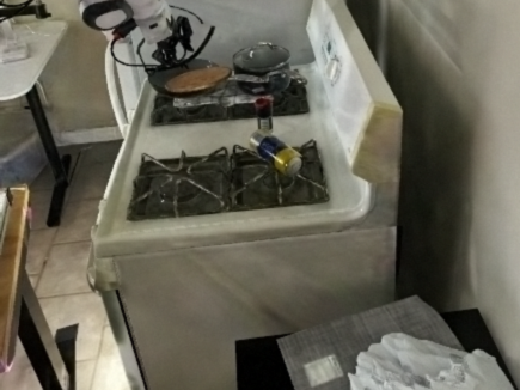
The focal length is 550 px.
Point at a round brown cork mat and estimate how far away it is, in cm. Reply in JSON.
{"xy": [181, 83], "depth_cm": 151.2}
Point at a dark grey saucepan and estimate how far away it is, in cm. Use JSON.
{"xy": [276, 75], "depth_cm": 151.9}
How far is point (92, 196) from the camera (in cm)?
271.7
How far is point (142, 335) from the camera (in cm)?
124.4
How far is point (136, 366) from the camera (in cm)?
131.4
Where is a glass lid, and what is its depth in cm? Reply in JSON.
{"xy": [281, 56], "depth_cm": 154.7}
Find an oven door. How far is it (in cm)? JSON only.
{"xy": [111, 298], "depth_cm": 119.4}
